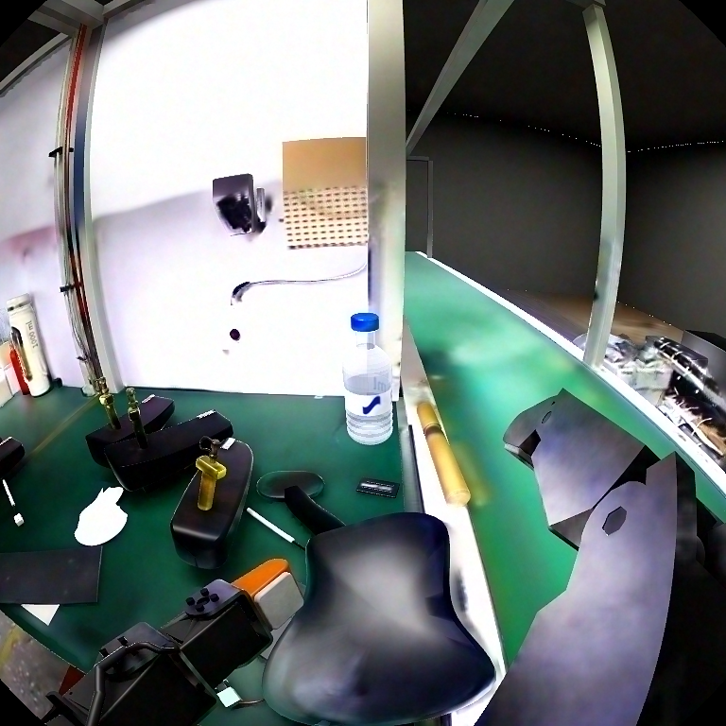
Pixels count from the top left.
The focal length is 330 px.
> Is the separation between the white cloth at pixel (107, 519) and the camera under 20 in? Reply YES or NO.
YES
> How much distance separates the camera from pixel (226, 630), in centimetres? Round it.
about 10 cm
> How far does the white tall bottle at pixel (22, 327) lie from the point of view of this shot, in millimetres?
about 501 mm
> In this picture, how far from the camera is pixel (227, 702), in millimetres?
about 139 mm
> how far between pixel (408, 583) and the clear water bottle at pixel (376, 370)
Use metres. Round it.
about 0.26 m
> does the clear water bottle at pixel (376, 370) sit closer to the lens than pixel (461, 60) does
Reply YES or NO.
YES
